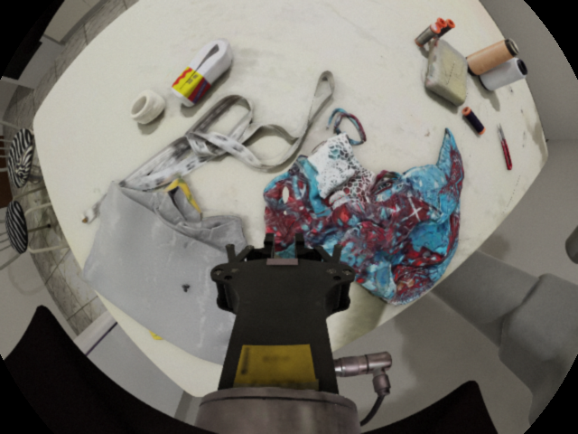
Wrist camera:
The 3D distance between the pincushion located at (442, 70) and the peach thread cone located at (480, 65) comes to 5.0 inches.
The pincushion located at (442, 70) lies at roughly 9.3 inches from the camera.
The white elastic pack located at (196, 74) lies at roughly 8.8 inches from the camera.
